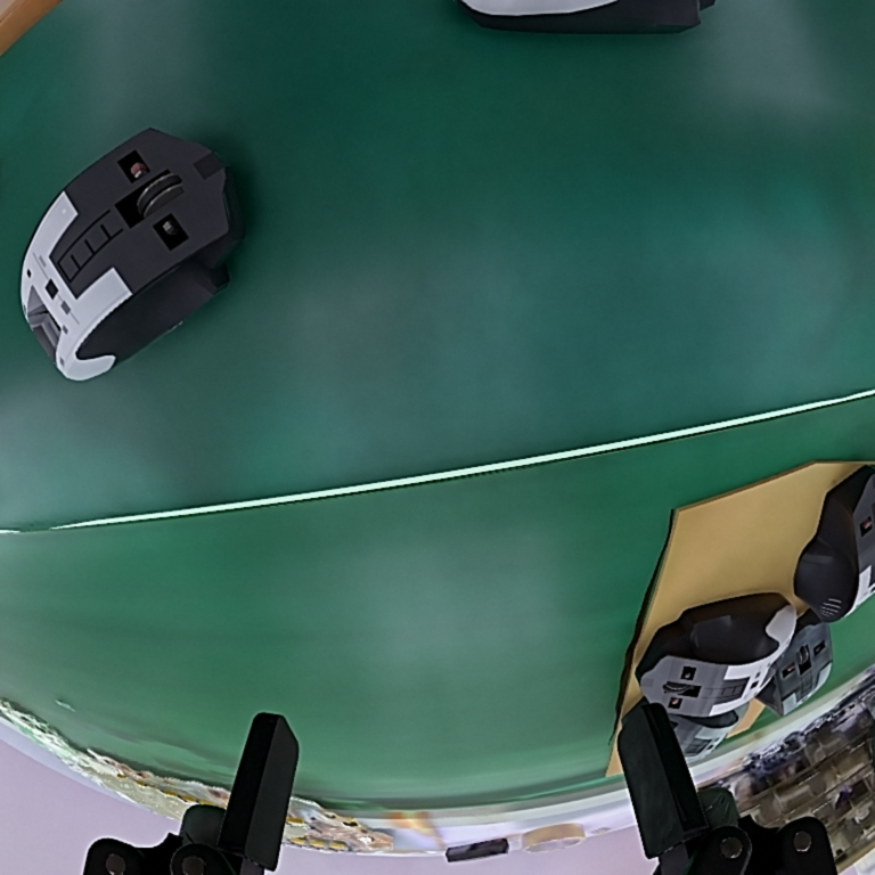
Input: The surface at (755, 503) — how far ahead of the fingertips along the approach axis?
A) 3.9 centimetres
B) 8.3 centimetres
C) 5.7 centimetres
Output: B
Input: The surface at (630, 689): nearer than 40 centimetres to the end effector's fingertips?
A) No
B) Yes
Output: B
Input: What's the forward offset of the surface at (193, 310) from the fingertips along the tool axis?
A) 23.6 centimetres
B) 13.7 centimetres
C) 7.9 centimetres
D) 4.6 centimetres
Output: C
Input: How far do I need to slide sideways to line up with the surface at (193, 310)?
A) 9.5 centimetres to the right
B) 9.5 centimetres to the left
Output: B
Input: What horizontal-and-vertical displacement aligns the gripper with the surface at (755, 503)?
A) 15.5 centimetres to the right, then 0.1 centimetres up
B) 15.5 centimetres to the left, then 0.1 centimetres up
Output: A
Input: in gripper-cam coordinates, is the surface at (193, 310) an up move or a down move?
A) up
B) down
Output: A
